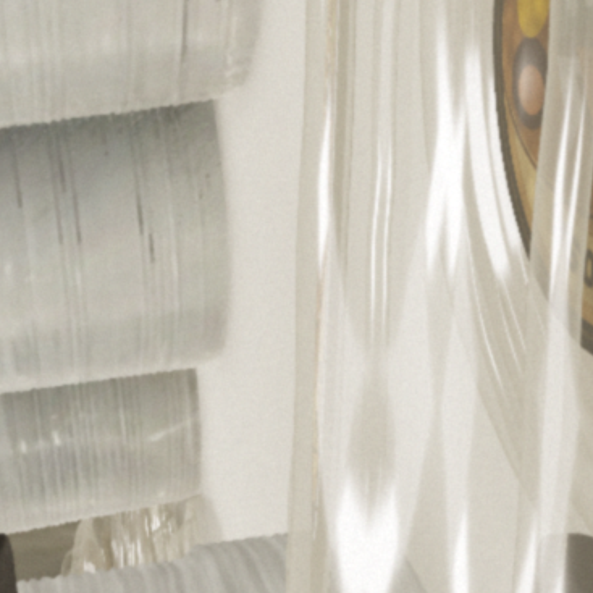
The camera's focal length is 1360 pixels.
the point at x=214, y=290 camera depth: 52.6 centimetres
the point at x=5, y=509 camera depth: 66.3 centimetres
the point at x=100, y=293 camera depth: 51.4 centimetres
the point at x=157, y=307 camera depth: 52.5 centimetres
